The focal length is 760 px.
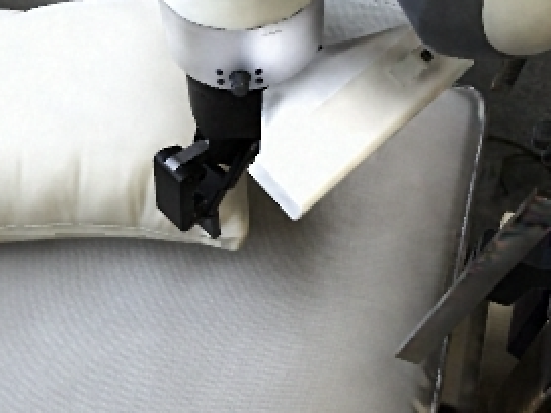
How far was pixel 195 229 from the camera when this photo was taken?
633 millimetres

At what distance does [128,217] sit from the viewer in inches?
24.99

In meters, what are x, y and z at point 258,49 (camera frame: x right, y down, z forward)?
(-0.009, -0.078, 0.376)

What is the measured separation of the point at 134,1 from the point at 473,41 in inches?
18.78

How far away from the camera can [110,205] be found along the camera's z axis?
2.054ft

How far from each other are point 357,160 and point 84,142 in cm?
30.8

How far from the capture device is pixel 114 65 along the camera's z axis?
66.5cm

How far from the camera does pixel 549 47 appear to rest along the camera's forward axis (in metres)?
0.32

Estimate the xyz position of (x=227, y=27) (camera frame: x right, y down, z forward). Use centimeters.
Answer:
(-2.3, -8.6, 36.1)

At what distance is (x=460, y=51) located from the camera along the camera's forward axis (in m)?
0.32

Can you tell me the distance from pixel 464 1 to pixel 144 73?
416 millimetres

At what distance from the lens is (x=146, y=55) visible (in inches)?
26.35

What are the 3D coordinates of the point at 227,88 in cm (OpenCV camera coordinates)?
(-2.6, -6.3, 40.1)

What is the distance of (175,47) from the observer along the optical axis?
0.40 metres

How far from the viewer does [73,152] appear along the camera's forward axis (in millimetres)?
619
